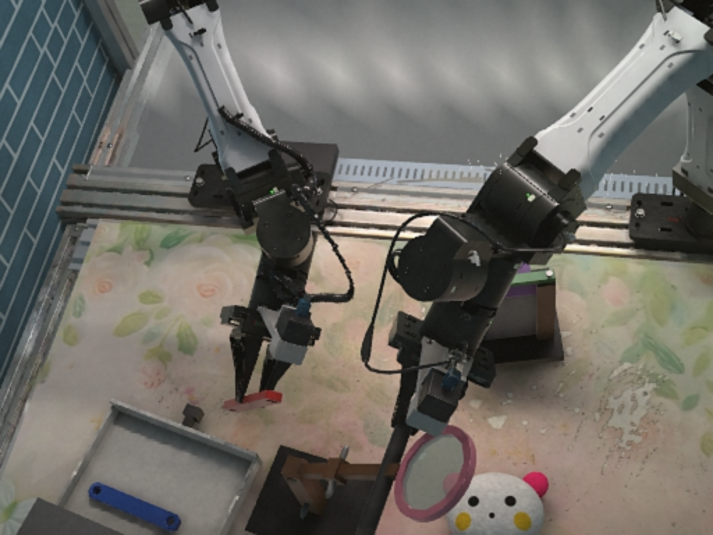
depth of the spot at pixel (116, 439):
1.24 m
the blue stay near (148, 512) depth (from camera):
1.18 m
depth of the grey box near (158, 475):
1.21 m
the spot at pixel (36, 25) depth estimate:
1.38 m
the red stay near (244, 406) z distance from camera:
1.09 m
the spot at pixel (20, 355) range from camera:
1.39 m
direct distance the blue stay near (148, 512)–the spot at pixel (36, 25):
0.69 m
